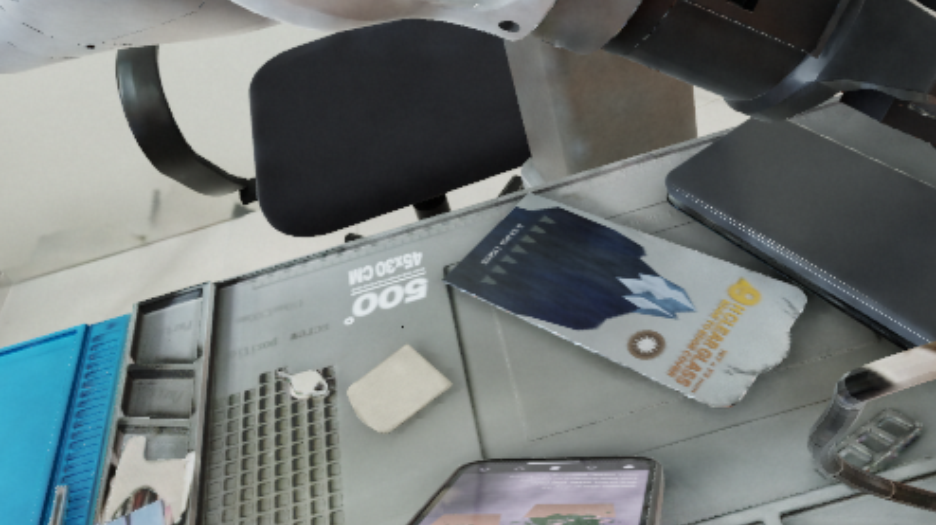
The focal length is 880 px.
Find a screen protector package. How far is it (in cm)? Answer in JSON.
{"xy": [684, 334], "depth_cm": 38.7}
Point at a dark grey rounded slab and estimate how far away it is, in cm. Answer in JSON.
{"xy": [855, 217], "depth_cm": 39.5}
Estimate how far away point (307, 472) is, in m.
0.386
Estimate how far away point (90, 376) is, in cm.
46.8
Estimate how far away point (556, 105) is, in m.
0.567
